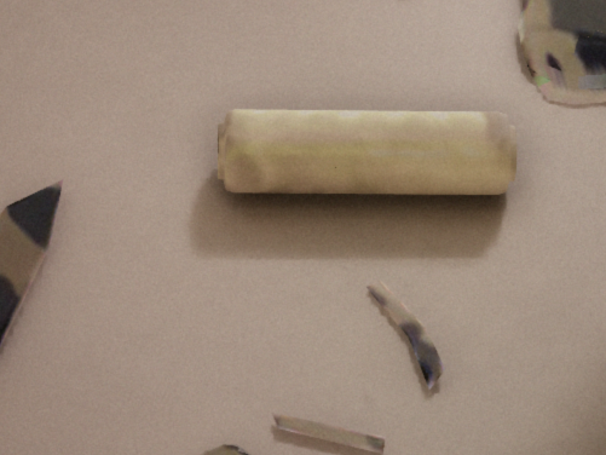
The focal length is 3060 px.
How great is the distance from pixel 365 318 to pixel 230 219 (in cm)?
3.5

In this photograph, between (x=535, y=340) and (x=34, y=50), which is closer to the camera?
(x=535, y=340)

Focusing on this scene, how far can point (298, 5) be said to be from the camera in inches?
24.98

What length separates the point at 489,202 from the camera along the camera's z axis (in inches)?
23.77

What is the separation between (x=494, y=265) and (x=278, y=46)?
2.73 inches

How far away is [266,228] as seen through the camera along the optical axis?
59.7 cm

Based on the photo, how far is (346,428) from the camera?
567 mm

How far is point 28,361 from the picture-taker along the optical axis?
0.575 meters

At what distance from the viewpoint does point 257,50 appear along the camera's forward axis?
0.626m

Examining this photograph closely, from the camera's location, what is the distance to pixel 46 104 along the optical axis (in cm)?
61.4

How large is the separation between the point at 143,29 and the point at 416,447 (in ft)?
0.378

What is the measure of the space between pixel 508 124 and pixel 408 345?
0.049 metres

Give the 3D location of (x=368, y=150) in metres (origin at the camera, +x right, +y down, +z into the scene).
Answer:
(0.013, -0.015, 0.591)

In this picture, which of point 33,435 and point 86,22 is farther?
point 86,22

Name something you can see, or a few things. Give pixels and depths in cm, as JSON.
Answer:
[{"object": "tiny fabric snippet", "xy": [391, 301], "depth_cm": 58.6}, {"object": "small cream cylinder", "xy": [335, 165], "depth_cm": 59.2}]

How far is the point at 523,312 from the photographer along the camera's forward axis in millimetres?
587

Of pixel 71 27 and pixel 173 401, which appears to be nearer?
pixel 173 401

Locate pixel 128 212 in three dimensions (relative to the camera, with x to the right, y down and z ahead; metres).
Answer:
(-0.034, -0.003, 0.598)
